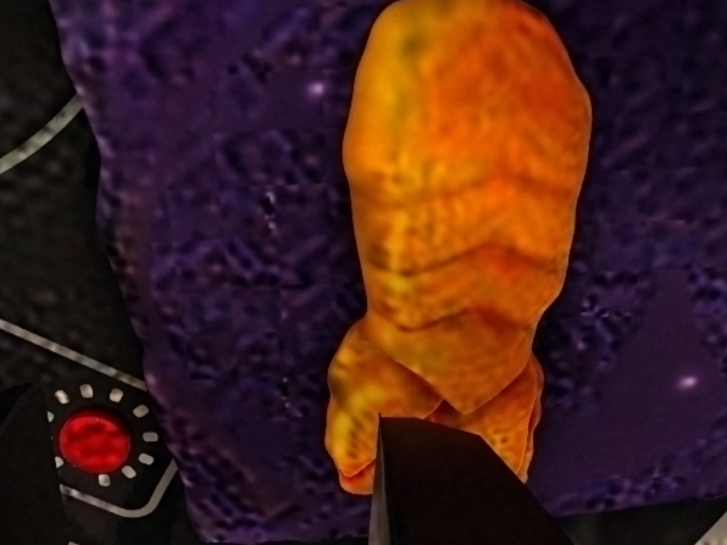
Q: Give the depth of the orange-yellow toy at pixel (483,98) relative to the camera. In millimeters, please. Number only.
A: 90
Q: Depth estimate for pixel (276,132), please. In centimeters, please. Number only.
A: 10.5
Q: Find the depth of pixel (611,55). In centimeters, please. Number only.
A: 10.4
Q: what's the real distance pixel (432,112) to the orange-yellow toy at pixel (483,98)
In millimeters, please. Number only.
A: 6
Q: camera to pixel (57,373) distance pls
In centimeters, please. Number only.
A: 13.0
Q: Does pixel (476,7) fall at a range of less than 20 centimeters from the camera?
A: Yes
